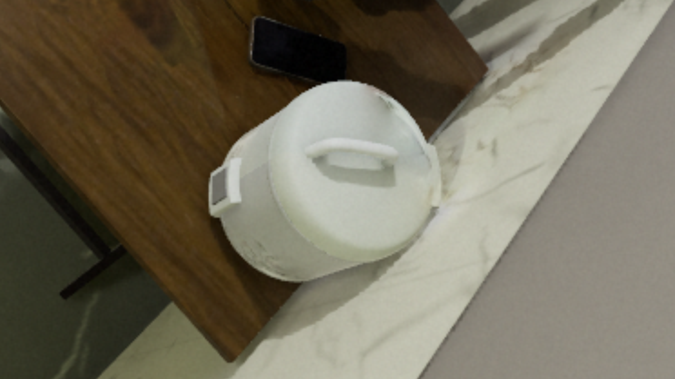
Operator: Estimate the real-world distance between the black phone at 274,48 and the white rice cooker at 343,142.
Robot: 0.359m.
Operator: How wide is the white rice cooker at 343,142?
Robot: 0.287m.
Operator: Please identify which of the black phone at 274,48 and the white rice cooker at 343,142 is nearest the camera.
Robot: The white rice cooker.
